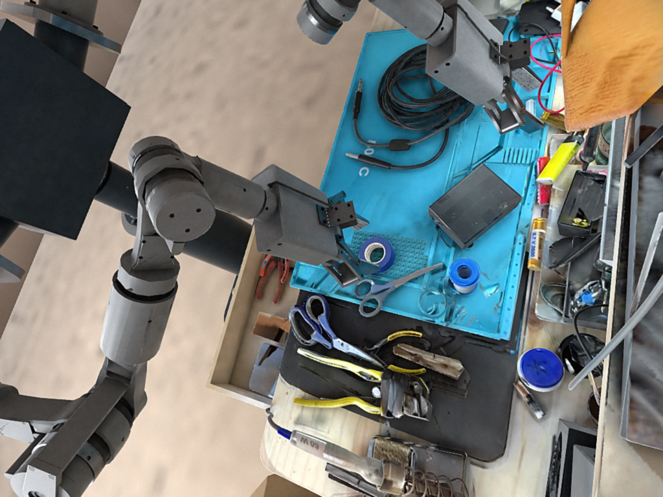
[INFO] depth margin the surface at <240, 281> over the grey soldering iron near <320, 446>: 32 cm
[INFO] camera-to-black soldering iron stand near <423, 467> distance: 52 cm
[INFO] nearer the camera, the solder spool near <472, 267> or the surface at <584, 125>: the surface at <584, 125>
